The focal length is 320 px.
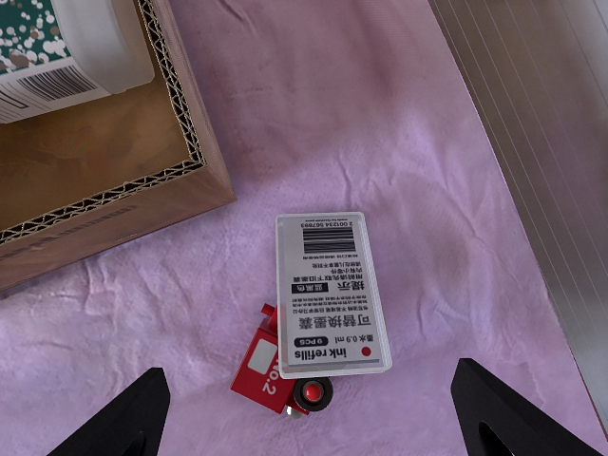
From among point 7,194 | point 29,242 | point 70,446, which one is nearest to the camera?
point 70,446

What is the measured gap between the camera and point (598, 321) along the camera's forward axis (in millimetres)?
410

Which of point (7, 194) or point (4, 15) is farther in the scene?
point (7, 194)

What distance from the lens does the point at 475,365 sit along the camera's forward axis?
0.278ft

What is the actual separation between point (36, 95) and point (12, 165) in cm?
5.5

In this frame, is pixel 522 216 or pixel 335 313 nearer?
pixel 335 313

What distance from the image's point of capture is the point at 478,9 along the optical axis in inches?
15.43

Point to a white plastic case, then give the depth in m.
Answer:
(331, 342), 0.150 m

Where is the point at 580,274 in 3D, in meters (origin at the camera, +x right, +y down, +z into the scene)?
(0.347, 0.058, 0.407)

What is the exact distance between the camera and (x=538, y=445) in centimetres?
6.1

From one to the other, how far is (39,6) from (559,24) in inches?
16.17

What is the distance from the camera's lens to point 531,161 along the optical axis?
1.339ft

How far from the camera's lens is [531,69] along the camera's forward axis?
0.358m

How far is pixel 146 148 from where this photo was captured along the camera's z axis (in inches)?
7.14

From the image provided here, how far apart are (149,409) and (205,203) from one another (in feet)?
0.341

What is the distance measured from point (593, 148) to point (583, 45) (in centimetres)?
10.0

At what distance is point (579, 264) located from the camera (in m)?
0.404

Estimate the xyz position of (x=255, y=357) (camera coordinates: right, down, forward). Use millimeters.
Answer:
(-25, 66, 164)
